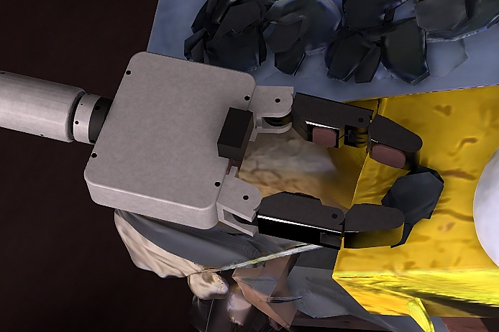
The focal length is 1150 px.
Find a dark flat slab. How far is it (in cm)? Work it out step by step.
Position in the image: (343, 57)
Endpoints: (333, 79), (363, 37)
Size in pixels = sqrt((363 - 333)^2 + (79 - 37)^2) = 52 px
Physical size: about 5.4 cm
Depth = focal length * physical size / size in pixels = 1150 * 5.4 / 52 = 119.4 cm
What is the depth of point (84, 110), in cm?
108.6
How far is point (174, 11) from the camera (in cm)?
136.3
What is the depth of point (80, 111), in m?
1.09
